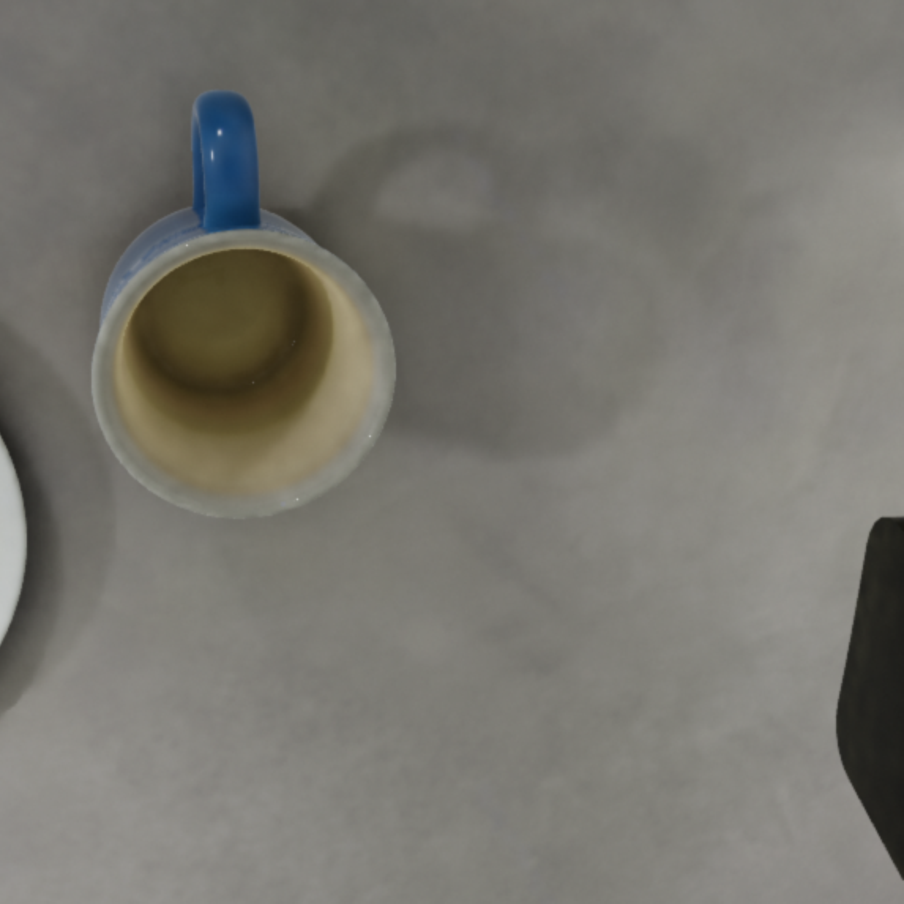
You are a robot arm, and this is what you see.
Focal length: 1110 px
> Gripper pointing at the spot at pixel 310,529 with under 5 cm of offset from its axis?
No
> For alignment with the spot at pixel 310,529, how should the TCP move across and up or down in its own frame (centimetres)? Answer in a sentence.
Aligning the claw with the spot at pixel 310,529 in the gripper's own frame takes 1.7 cm to the left and 10.9 cm down.
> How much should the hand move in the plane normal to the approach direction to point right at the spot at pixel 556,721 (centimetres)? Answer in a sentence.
Translate 6.0 cm to the right and 18.8 cm down.
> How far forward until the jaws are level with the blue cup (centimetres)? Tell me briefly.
Around 18.2 cm to go.
